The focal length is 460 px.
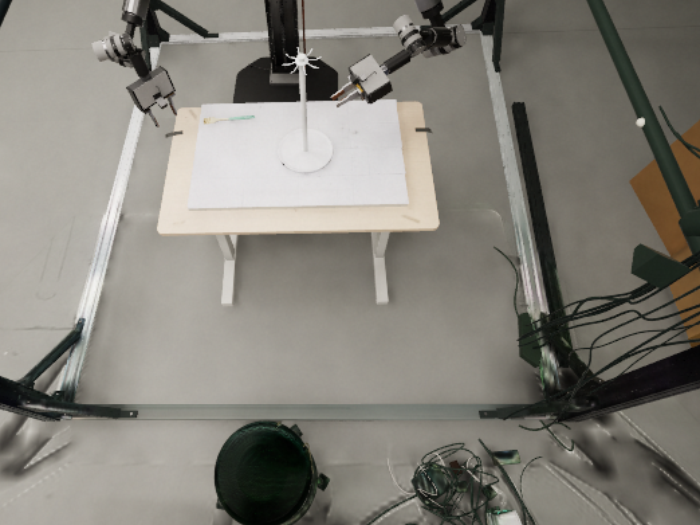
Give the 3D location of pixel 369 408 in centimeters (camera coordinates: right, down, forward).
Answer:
(7.4, 59.7, 191.9)

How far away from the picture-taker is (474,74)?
2.85 m

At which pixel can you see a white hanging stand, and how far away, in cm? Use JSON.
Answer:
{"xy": [318, 151], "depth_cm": 172.9}

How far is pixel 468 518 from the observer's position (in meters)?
1.79

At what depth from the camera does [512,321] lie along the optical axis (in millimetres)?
2155

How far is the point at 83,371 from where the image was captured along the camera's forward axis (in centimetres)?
192.5

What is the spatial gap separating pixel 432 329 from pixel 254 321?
2.622 ft

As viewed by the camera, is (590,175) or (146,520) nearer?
(146,520)

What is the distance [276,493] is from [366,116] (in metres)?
1.37

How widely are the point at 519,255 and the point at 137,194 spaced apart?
1950 mm

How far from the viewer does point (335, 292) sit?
2168mm

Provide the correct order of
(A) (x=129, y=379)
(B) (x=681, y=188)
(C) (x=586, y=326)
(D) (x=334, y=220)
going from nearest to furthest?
(B) (x=681, y=188) → (D) (x=334, y=220) → (A) (x=129, y=379) → (C) (x=586, y=326)

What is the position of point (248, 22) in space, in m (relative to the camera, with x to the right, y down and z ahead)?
(-0.670, -1.580, 2.998)

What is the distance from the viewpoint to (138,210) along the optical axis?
7.576 feet

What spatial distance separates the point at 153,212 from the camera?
90.82 inches

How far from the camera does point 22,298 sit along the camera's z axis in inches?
80.89

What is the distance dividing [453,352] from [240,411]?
94.4 centimetres

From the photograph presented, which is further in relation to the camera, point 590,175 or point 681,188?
point 590,175
